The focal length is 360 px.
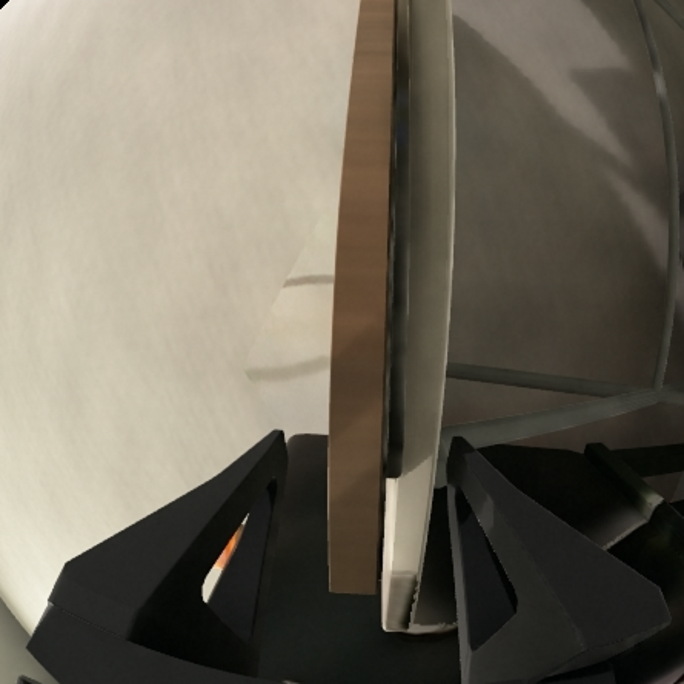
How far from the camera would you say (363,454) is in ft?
0.244

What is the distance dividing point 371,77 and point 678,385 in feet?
1.648

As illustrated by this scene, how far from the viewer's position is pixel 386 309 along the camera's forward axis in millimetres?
76

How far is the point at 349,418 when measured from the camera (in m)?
0.075

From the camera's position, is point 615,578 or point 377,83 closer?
point 615,578

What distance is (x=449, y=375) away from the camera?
1.346ft

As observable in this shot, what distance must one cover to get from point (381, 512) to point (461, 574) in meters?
0.032

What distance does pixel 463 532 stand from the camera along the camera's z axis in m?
0.085

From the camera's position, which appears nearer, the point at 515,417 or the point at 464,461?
the point at 464,461

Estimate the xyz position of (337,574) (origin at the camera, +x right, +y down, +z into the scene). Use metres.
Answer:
(-0.002, 0.055, 0.073)

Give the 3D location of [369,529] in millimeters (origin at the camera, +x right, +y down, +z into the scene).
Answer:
(6, 42, 73)

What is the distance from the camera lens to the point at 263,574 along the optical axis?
0.082 meters

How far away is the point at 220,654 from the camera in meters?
0.052

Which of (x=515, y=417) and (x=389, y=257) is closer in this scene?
(x=389, y=257)

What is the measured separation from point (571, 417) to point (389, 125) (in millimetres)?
277

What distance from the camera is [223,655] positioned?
2.08 inches

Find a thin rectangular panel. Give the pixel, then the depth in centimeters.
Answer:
[363,441], 7.4 centimeters

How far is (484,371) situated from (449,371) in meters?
0.042
